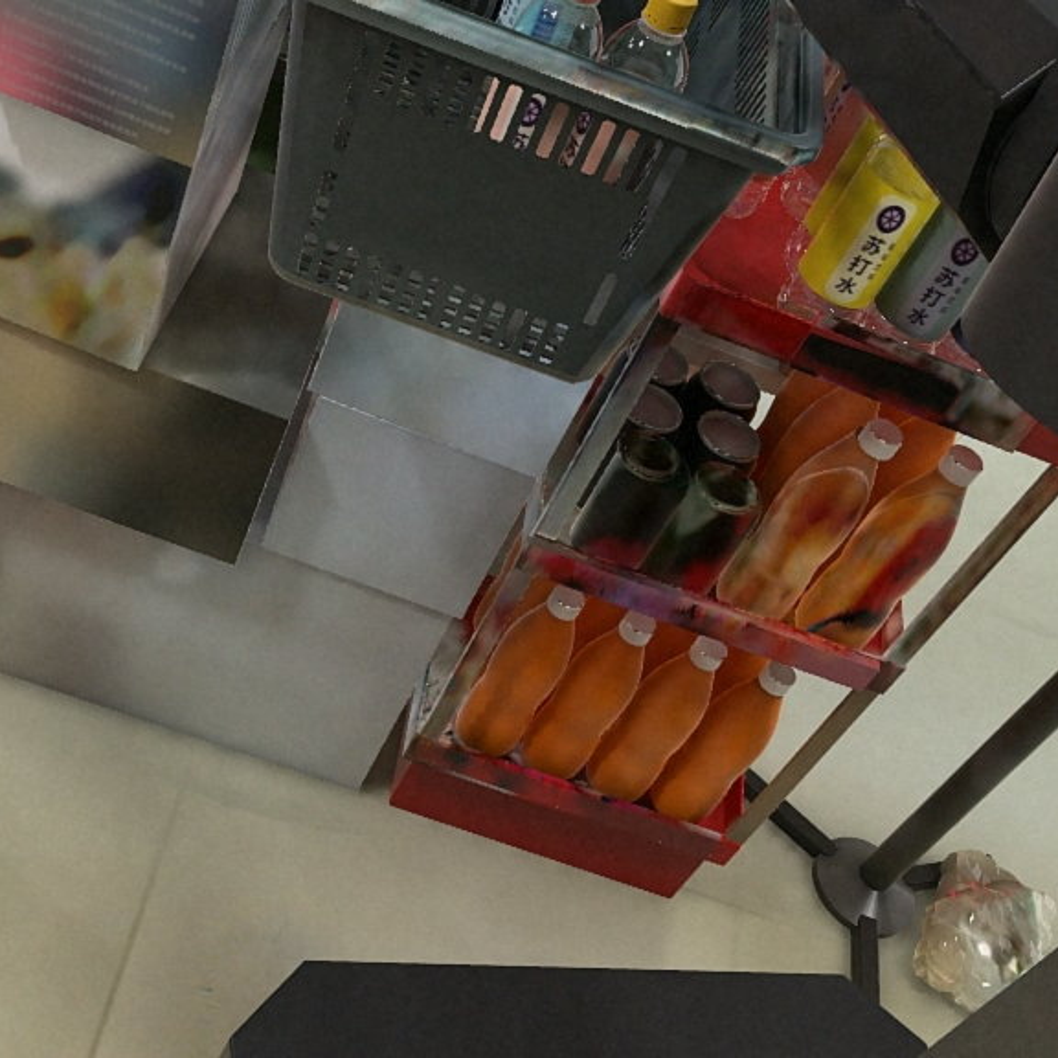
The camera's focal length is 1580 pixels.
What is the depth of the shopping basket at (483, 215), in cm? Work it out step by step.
Actual size ≈ 28.3 cm
Opposite edges: (274, 191), (741, 191)
Apparent size = 741 − 274 = 467 px
Depth = focal length × actual size / apparent size = 1580 × 28.3 / 467 = 95.7 cm
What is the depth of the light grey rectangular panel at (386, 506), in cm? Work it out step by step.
Actual size ≈ 19.1 cm
Opposite edges: (286, 469), (499, 549)
Apparent size = √((499 − 286)² + (549 − 469)²) = 228 px
Depth = focal length × actual size / apparent size = 1580 × 19.1 / 228 = 132.4 cm
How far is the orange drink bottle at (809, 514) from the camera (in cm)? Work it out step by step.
Actual size ≈ 6.4 cm
Opposite edges: (779, 492), (844, 539)
Apparent size = √((844 − 779)² + (539 − 492)²) = 80 px
Depth = focal length × actual size / apparent size = 1580 × 6.4 / 80 = 126.4 cm
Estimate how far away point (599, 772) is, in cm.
154.6
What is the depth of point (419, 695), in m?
1.550
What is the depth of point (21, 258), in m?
1.165
